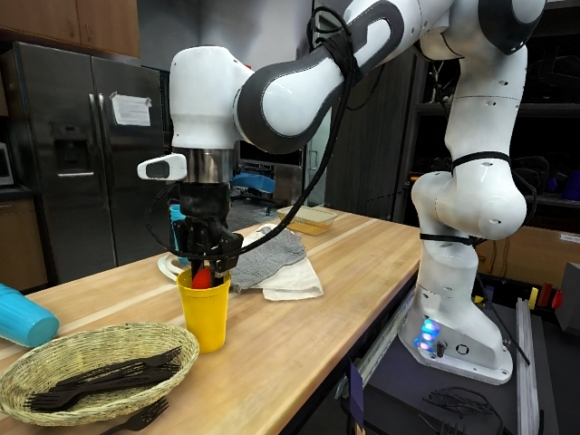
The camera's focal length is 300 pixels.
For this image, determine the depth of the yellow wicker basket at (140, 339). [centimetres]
47.4cm.

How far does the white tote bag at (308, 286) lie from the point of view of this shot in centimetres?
68.2cm.

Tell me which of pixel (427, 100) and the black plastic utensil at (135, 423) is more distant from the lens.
Pixel (427, 100).

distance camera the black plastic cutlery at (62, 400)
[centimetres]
37.8cm.

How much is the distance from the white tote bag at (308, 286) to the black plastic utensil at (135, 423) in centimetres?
40.1cm.

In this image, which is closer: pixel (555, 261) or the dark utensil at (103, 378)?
The dark utensil at (103, 378).

